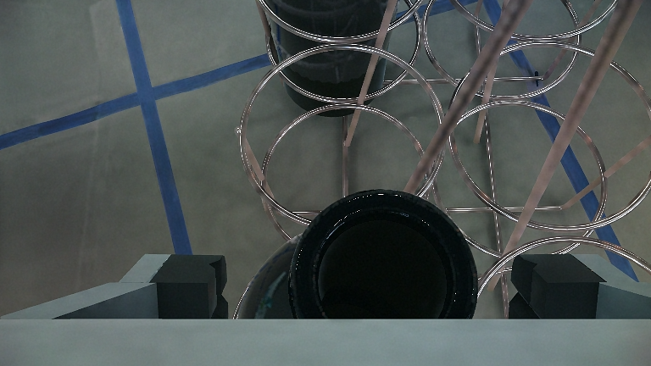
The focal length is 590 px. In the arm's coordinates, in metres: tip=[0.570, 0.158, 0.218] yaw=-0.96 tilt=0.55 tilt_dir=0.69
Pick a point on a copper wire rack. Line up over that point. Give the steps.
Copper wire rack: pixel (489, 63)
Spot straight below the gripper: (360, 353)
Offset right in the picture ≈ 0.023 m
Offset up in the picture ≈ 0.040 m
Picture right, in the arm's axes = (cos(yaw), sin(yaw)) = (cos(-0.96), sin(-0.96)) = (0.574, -0.819)
Picture up, in the arm's axes = (-sin(yaw), cos(yaw)) = (0.819, 0.574)
Move = offset right × picture right + offset up × picture up = 0.023 × (0.574, -0.819) + 0.040 × (0.819, 0.574) = (0.046, 0.004) m
New position = tip + move = (0.570, 0.158) + (0.046, 0.004) = (0.616, 0.162) m
Distance to move = √(0.046² + 0.004²) = 0.046 m
Lined up already (within 0.02 m)? 0.046 ≥ 0.02, so no
